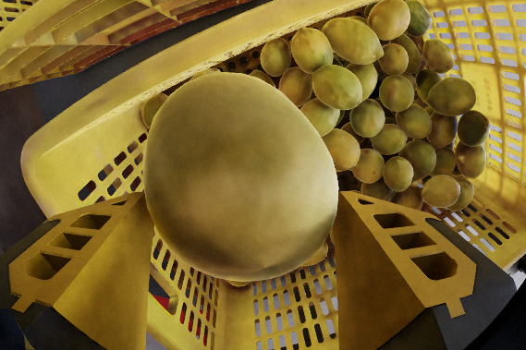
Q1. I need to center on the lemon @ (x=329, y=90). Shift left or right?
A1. right

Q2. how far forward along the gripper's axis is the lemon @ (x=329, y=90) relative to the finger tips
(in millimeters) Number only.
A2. 202

